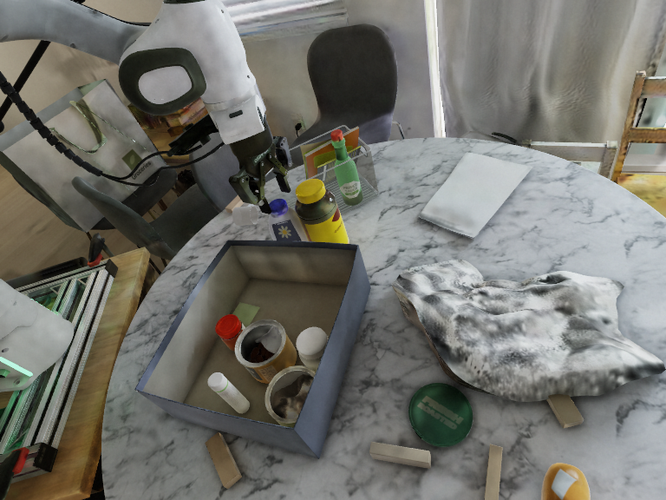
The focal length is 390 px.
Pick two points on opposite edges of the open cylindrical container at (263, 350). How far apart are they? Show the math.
Actual size ≈ 8.1 cm
Opposite edges: (243, 365), (287, 334)
Apparent size = √((287 - 243)² + (365 - 334)²) = 54 px
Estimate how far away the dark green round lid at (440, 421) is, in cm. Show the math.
Actual size ≈ 8.7 cm
Opposite edges: (440, 383), (440, 447)
Apparent size = 447 - 383 = 64 px
Distance = focal length · actual size / apparent size = 390 · 8.7 / 64 = 53.0 cm
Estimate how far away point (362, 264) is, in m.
0.676
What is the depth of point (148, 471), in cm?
59.6
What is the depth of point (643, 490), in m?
0.437
